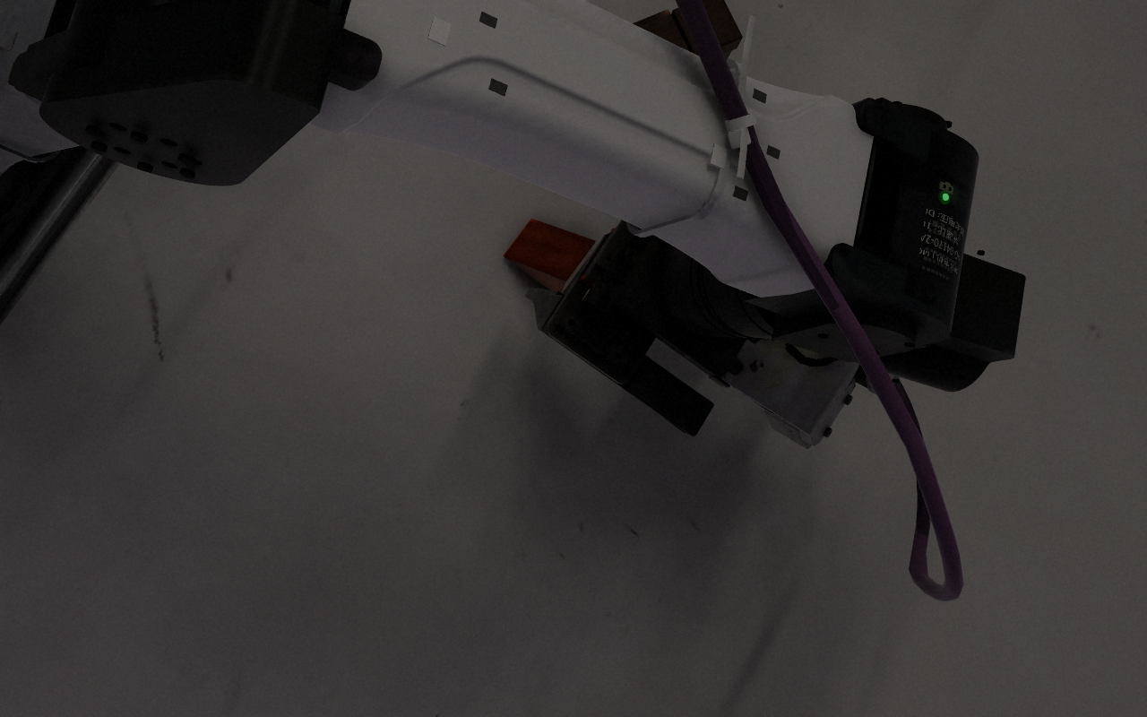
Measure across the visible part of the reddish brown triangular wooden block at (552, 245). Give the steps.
Physical size ≈ 3.5 cm
Edges: (531, 276), (564, 229)
Apparent size = sqrt((564 - 531)^2 + (276 - 229)^2) = 57 px
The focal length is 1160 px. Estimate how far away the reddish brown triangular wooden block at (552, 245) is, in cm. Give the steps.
Distance from the camera = focal length * physical size / apparent size = 1160 * 3.5 / 57 = 71.2 cm
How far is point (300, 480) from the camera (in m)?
0.669
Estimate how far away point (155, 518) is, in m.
0.659
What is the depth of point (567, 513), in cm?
67.9
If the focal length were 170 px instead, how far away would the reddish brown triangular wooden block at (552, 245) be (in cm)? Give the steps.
Distance from the camera = focal length * physical size / apparent size = 170 * 3.5 / 57 = 10.4 cm
